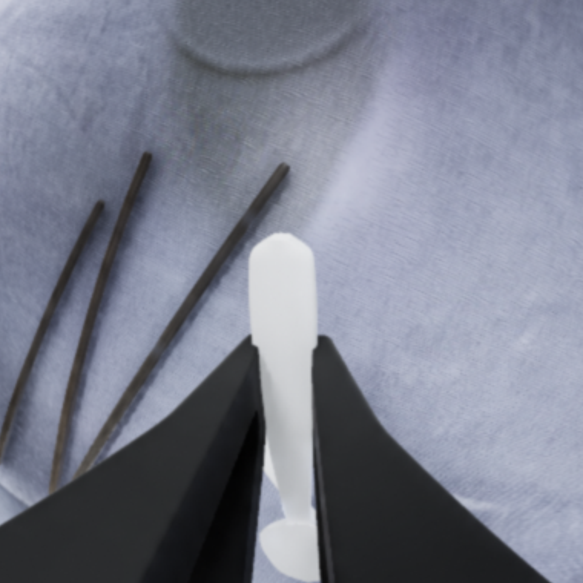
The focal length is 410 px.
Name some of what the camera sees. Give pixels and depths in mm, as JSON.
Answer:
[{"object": "chopstick", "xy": [60, 450], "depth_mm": 217}, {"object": "white plastic spoon", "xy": [286, 424], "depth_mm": 79}]

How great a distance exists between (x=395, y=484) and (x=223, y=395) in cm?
2.7

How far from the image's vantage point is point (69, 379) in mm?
197

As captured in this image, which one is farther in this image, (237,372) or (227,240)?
(227,240)

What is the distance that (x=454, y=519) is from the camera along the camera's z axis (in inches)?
1.19

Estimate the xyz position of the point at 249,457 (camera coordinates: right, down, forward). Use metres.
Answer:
(-0.008, 0.030, 0.070)

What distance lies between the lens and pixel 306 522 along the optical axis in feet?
0.346

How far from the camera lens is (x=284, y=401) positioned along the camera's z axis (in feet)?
0.251

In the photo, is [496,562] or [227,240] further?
[227,240]

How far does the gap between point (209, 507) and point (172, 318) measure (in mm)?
137

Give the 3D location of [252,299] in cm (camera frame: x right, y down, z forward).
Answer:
(-0.7, 0.1, 6.9)

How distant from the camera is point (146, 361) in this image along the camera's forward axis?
181mm

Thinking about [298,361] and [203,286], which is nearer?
[298,361]

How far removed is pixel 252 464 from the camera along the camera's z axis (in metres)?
0.069

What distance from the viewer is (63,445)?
21.6cm

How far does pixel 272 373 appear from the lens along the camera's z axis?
74mm

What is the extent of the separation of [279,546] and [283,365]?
10.5cm

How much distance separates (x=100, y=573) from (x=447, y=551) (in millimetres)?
26
